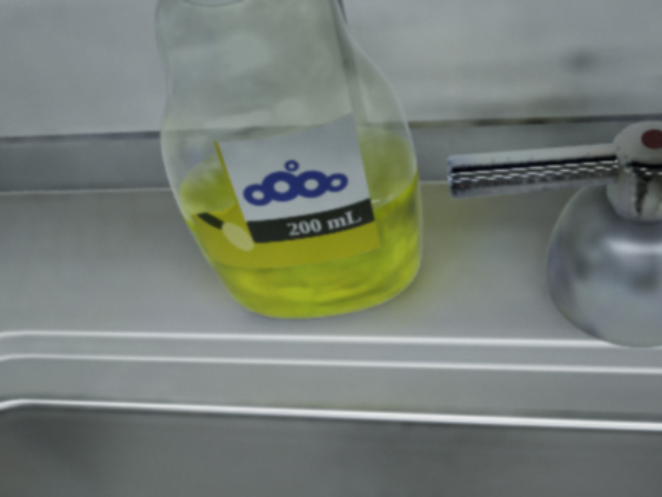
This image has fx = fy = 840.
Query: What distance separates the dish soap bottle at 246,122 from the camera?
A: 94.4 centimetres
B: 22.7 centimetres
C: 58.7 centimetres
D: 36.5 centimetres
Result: B
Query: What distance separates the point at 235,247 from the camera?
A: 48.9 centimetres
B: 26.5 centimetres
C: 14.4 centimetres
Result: B
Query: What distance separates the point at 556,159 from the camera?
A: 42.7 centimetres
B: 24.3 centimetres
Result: B
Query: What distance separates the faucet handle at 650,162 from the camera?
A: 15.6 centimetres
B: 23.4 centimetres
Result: B
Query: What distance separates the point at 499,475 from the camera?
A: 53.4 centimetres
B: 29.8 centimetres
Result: B
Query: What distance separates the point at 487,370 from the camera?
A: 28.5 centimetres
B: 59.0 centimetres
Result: A
